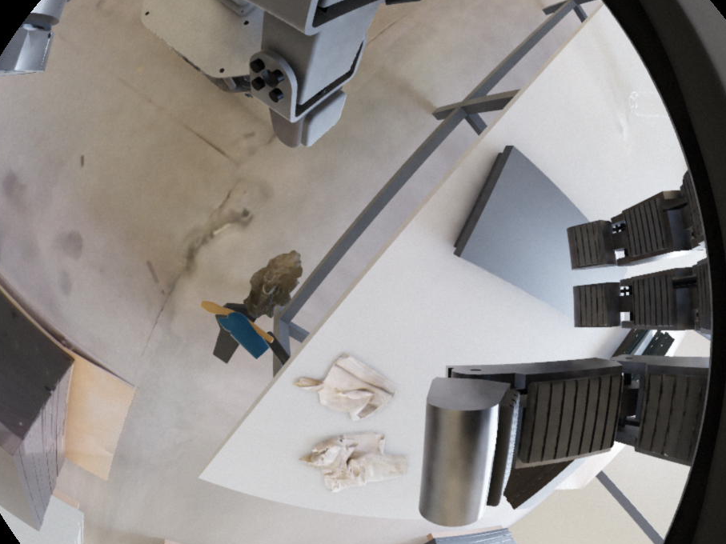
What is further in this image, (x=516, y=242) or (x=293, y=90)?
(x=516, y=242)

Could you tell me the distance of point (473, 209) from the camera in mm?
427

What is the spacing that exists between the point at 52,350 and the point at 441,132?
6.477ft

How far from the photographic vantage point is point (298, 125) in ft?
0.294

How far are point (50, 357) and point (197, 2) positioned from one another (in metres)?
1.558

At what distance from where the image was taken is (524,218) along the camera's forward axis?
0.400 m

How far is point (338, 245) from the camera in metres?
1.008

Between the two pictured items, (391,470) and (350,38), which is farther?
(391,470)

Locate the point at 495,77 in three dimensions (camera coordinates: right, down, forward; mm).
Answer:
(490, -748, 910)

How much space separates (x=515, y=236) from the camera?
0.406 meters

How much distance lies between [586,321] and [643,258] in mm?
47

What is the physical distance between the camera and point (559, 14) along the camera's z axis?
2.741 feet

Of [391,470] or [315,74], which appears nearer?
[315,74]

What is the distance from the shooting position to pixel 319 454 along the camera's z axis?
53.2 centimetres

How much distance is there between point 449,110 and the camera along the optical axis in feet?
3.328

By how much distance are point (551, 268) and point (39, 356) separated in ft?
6.266

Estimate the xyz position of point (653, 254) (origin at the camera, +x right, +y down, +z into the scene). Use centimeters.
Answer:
(12.0, -0.9, 8.4)
